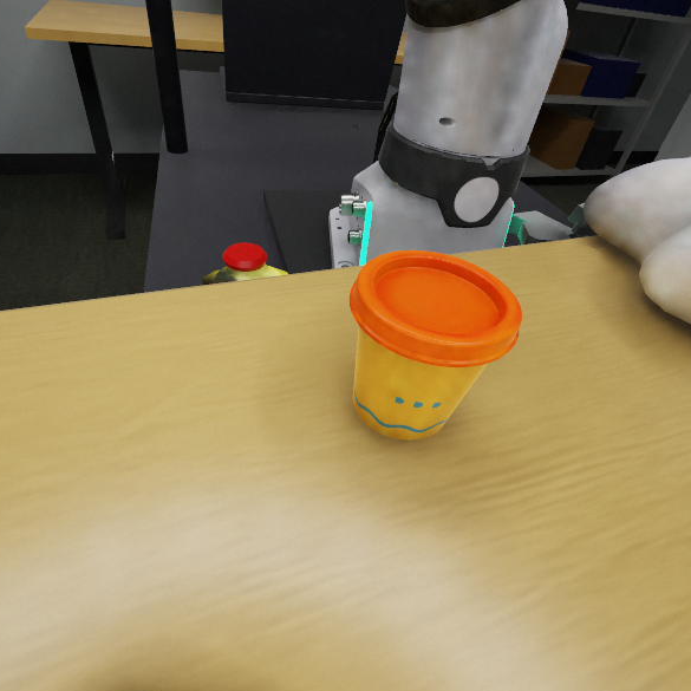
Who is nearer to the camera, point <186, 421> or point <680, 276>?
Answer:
point <186, 421>
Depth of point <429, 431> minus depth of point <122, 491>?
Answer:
about 2.5 centimetres
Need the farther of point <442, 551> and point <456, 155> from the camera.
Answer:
point <456, 155>
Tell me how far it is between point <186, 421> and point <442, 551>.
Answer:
about 9.5 centimetres
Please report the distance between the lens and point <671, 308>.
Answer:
about 23.4 centimetres
